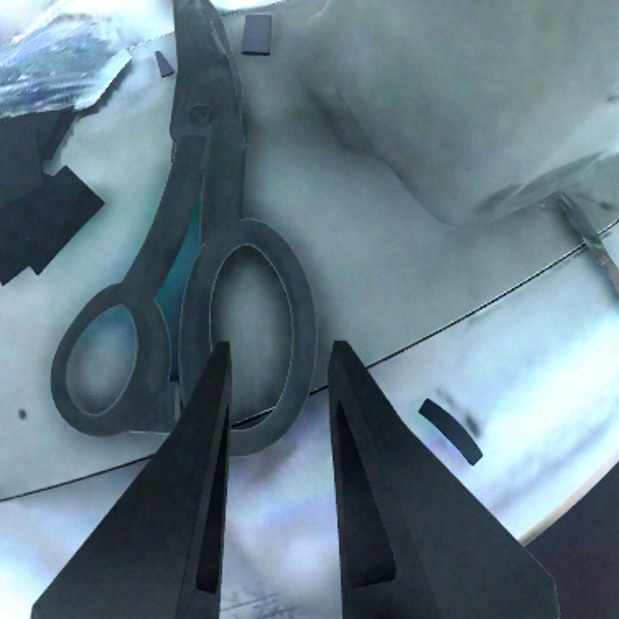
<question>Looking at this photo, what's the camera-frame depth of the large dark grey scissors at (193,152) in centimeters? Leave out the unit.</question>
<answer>12.9</answer>
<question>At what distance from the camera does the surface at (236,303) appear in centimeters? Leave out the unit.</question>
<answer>13.6</answer>
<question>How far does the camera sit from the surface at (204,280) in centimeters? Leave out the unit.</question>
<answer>12.4</answer>
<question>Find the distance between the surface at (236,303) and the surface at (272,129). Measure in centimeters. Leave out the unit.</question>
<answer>7.2</answer>
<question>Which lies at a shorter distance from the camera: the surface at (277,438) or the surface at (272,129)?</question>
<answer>surface at (277,438)</answer>
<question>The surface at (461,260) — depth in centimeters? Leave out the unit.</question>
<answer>14.9</answer>
